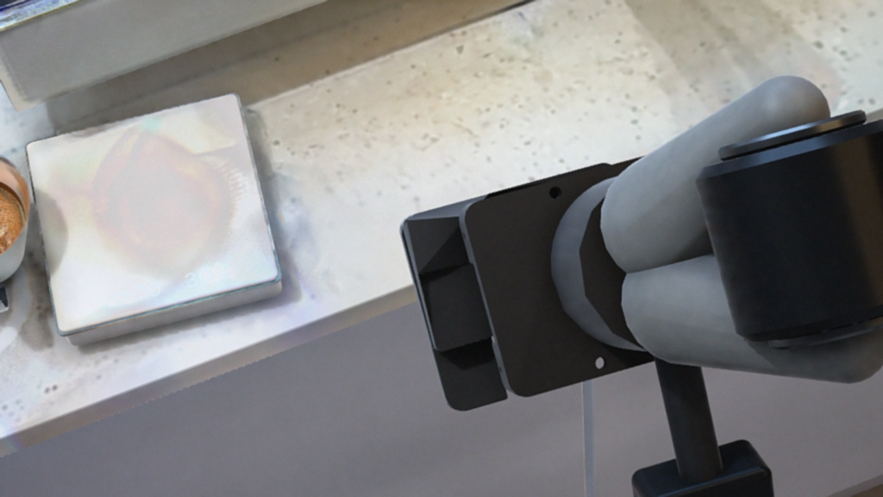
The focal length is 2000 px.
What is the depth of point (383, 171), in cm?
110.2
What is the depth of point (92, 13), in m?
1.04
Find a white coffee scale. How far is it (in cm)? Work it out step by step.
Location: (177, 215)
Opposite edges: (42, 246), (261, 193)
Span in the image = √((261 - 42)² + (246 - 193)²) = 225 px
Actual span ≈ 12.1 cm
Depth = focal length × actual span / span in the image = 2000 × 12.1 / 225 = 107.6 cm
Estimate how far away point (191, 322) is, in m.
1.07
